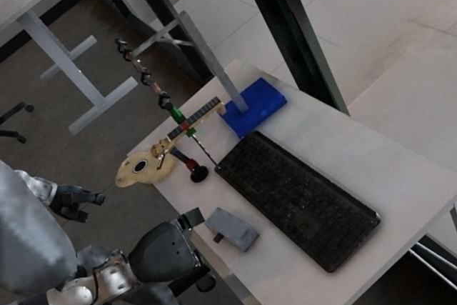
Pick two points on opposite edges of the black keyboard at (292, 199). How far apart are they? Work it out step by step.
Real size ≈ 13.1 cm
Endpoints: (272, 222), (317, 172)
Size in pixels = √((317 − 272)² + (222 − 172)²) = 67 px
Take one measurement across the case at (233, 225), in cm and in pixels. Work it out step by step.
Real size ≈ 5.3 cm
Endpoints: (225, 241), (238, 217)
Size in pixels = √((238 − 225)² + (241 − 217)²) = 27 px
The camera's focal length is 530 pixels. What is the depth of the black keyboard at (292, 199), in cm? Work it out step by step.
Depth = focal length × real size ÷ size in pixels = 530 × 13.1 ÷ 67 = 103.6 cm
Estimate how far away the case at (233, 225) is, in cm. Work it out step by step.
Depth = focal length × real size ÷ size in pixels = 530 × 5.3 ÷ 27 = 104.0 cm
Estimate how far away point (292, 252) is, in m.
0.949
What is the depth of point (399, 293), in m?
1.633
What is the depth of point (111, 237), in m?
2.441
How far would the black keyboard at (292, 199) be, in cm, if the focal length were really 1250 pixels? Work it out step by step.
Depth = focal length × real size ÷ size in pixels = 1250 × 13.1 ÷ 67 = 244.4 cm
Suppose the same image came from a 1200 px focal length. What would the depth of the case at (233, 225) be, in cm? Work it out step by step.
Depth = focal length × real size ÷ size in pixels = 1200 × 5.3 ÷ 27 = 235.6 cm
